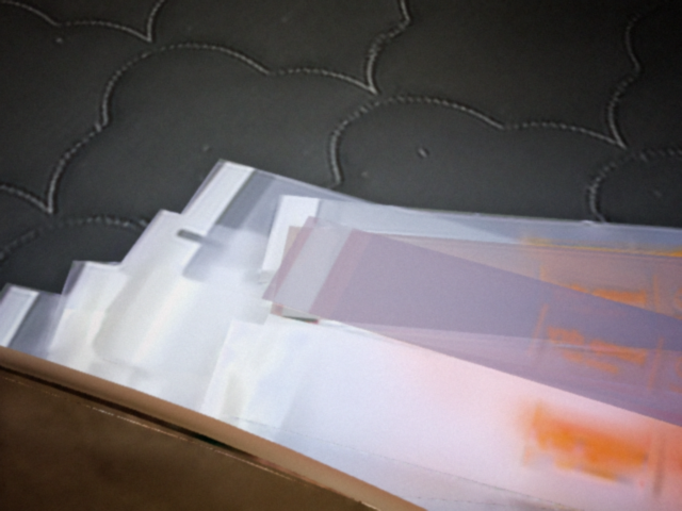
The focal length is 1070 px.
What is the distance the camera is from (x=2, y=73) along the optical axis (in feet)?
1.691

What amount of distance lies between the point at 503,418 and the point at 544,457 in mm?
19

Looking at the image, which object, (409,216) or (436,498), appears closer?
(436,498)

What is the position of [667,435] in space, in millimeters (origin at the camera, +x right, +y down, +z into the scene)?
(110, 61, 359)

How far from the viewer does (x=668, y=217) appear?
0.436 meters

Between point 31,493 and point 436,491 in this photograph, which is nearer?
point 31,493

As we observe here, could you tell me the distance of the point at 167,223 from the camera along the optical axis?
43.7 centimetres

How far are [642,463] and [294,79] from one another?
248 mm

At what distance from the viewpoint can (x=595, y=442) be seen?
1.174ft

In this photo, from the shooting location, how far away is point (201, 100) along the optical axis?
1.632ft

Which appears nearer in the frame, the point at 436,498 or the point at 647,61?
the point at 436,498

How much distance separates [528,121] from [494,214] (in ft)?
0.233

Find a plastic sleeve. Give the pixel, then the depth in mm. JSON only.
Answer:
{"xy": [549, 264], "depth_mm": 409}

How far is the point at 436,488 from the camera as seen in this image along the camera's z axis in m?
0.350

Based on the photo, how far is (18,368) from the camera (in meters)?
0.167

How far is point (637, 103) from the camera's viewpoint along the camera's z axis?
0.487 metres

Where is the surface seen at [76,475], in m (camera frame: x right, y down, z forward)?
(-0.046, 0.038, 0.184)

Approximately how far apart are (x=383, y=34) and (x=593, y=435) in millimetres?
247
